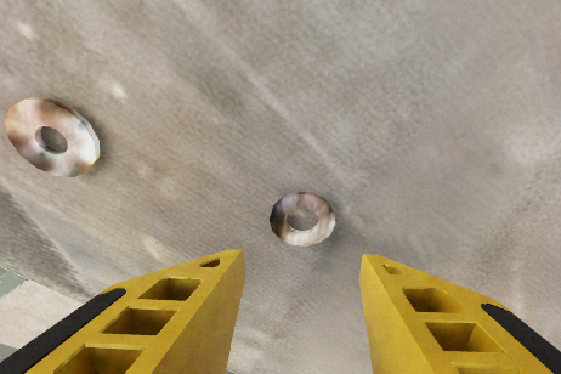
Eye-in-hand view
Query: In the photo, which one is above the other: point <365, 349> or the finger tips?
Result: the finger tips
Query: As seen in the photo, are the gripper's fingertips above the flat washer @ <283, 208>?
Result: no
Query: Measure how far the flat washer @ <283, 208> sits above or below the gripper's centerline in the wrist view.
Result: 1.1 cm up
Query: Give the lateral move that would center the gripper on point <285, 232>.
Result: 0.7 cm to the left
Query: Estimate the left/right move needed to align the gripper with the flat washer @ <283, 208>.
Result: 0.7 cm to the left
